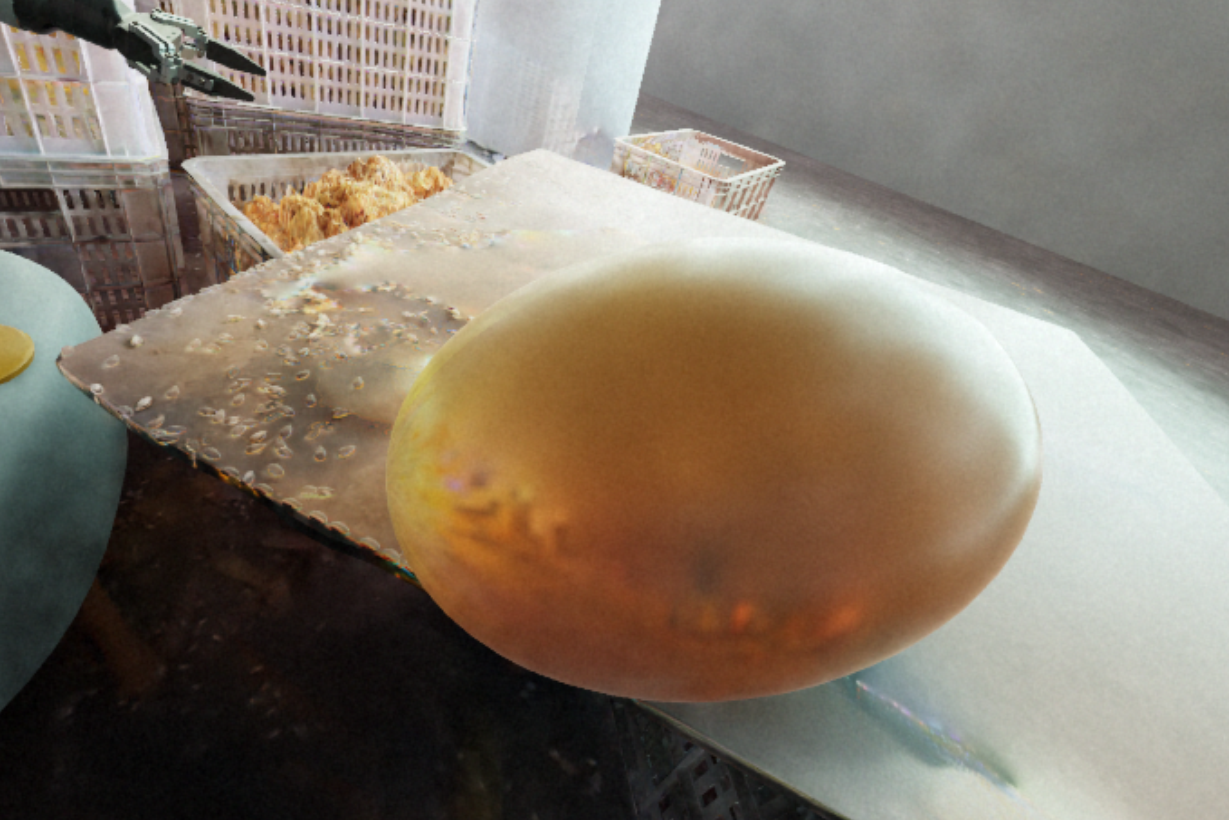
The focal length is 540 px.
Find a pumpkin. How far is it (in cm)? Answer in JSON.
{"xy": [833, 533], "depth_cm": 18.8}
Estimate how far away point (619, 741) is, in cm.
52.8
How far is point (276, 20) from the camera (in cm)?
92.7
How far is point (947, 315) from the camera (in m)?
0.24
